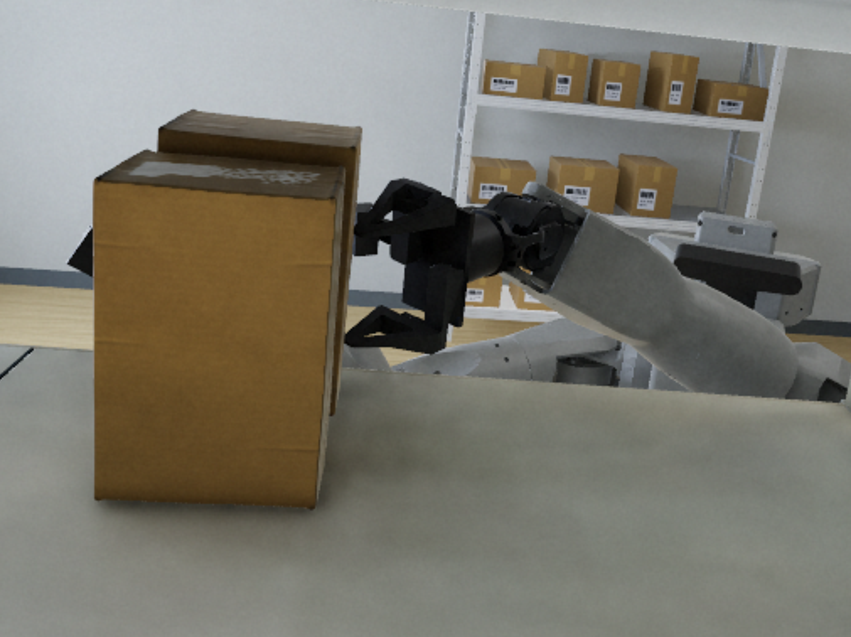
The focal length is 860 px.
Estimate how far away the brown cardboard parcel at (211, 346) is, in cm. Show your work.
Real size: about 21.0 cm
Opposite edges: (204, 503), (220, 156)
Size in pixels = sqrt((220 - 204)^2 + (503 - 156)^2) = 347 px
Depth = focal length * real size / size in pixels = 860 * 21.0 / 347 = 52.0 cm
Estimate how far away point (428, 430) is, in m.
0.639
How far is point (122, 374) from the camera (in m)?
0.490
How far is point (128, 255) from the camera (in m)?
0.472
